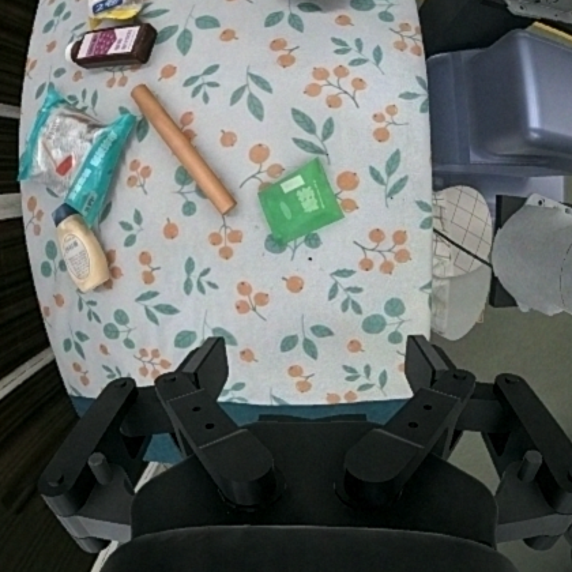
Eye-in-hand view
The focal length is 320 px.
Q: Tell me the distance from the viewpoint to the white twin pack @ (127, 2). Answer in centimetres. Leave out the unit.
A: 32.8
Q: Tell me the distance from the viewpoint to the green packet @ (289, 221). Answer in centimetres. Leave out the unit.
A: 42.1
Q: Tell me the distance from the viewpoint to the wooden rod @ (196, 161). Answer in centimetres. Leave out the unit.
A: 39.7
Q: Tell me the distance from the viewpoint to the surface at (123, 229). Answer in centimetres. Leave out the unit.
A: 45.5
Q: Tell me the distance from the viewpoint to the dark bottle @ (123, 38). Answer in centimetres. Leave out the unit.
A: 34.2
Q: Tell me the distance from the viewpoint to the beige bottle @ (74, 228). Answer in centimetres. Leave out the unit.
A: 42.3
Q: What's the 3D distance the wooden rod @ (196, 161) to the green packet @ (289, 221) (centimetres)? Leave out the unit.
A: 14.8
